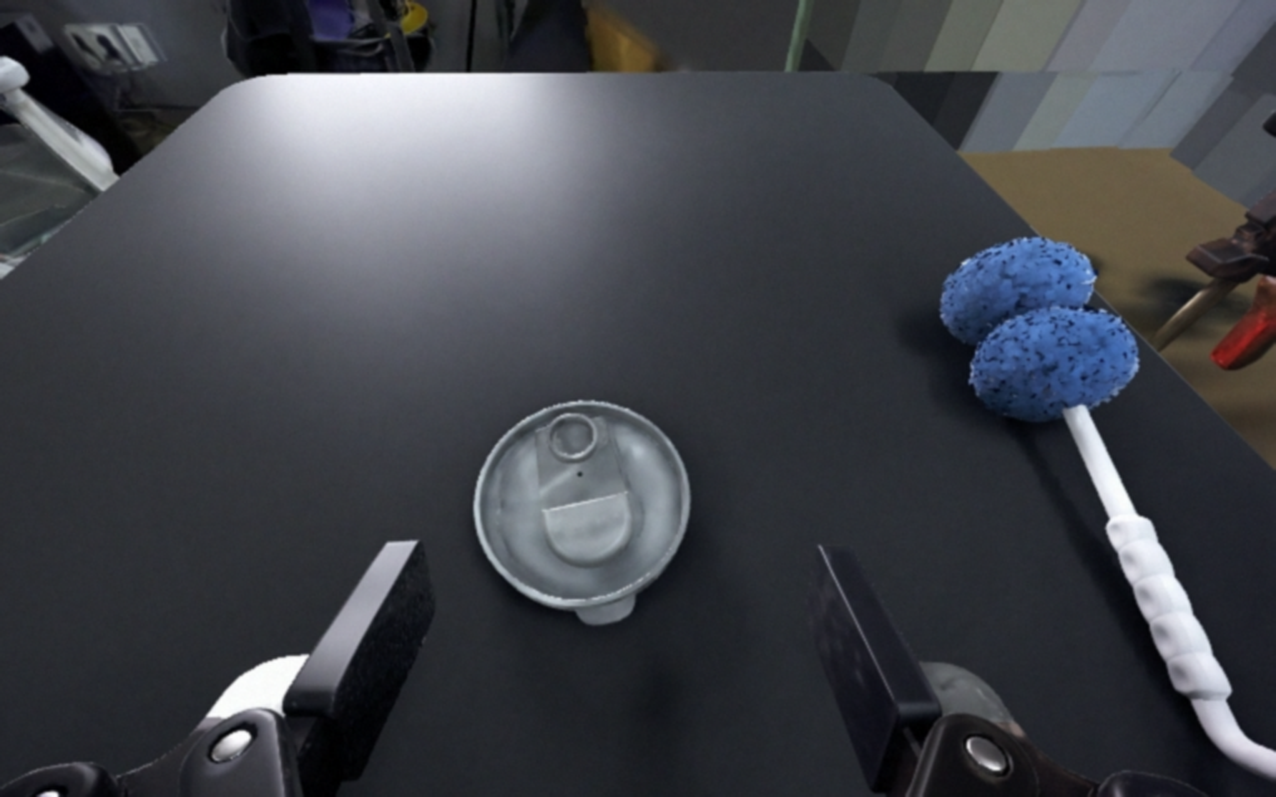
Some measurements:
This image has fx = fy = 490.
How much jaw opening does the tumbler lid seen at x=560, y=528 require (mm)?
87 millimetres
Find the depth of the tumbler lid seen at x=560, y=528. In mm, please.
192 millimetres
